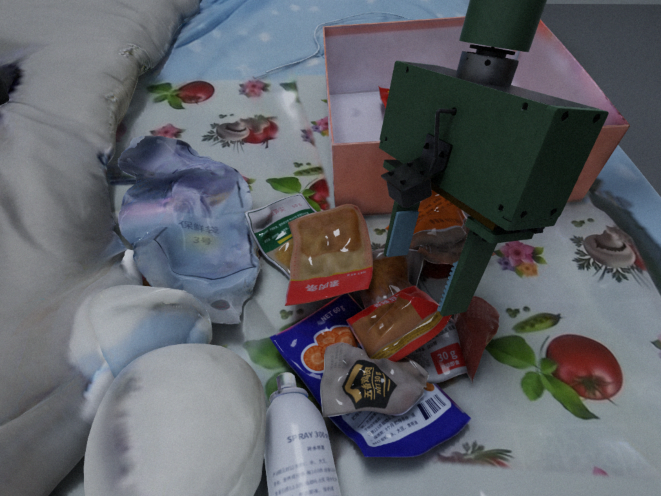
Depth of the grey snack packet at (368,387) from the viewer? Reply in plain English.
=> Roughly 318 millimeters from the viewpoint.
Depth of the blue plastic bag at (201,201) from the viewer? Reply in plain English.
=> Roughly 486 millimeters from the viewpoint.
Depth of the spot at pixel (507,115) from the viewer? Reply in plain English.
=> Roughly 226 millimeters from the viewpoint.
